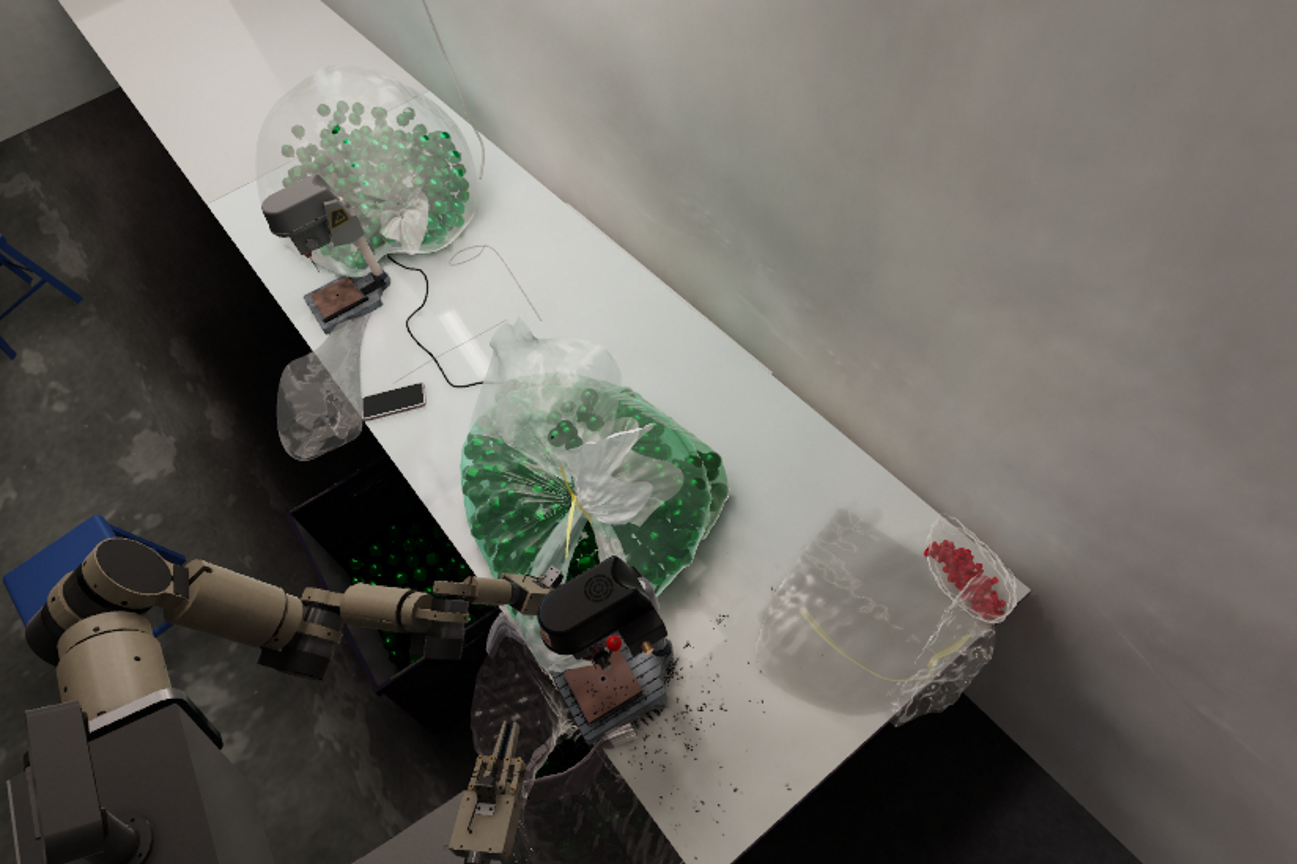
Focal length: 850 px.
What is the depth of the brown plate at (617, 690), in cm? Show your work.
Real size ≈ 10.9 cm
Opposite edges: (576, 698), (630, 671)
Size in pixels = √((630 − 576)² + (698 − 671)²) = 60 px
Distance from the camera = focal length × real size / size in pixels = 850 × 10.9 / 60 = 154.4 cm
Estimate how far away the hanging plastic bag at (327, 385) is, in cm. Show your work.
Real size ≈ 19.2 cm
Opposite edges: (280, 381), (360, 388)
Size in pixels = √((360 − 280)² + (388 − 381)²) = 80 px
Distance from the camera = focal length × real size / size in pixels = 850 × 19.2 / 80 = 204.0 cm
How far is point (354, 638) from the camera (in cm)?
206.5
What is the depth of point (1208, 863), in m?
1.66
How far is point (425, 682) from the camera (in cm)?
207.4
